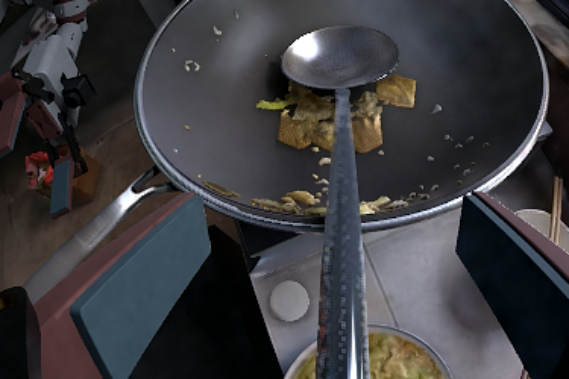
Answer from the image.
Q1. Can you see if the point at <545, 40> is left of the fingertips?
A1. No.

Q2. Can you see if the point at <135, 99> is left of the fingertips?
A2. Yes.

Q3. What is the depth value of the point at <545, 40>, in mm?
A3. 300 millimetres.

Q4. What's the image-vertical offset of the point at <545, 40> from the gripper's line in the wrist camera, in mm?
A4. 134 millimetres up.

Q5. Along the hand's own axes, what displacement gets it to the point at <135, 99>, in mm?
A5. 164 millimetres left / 47 millimetres up / 144 millimetres forward.

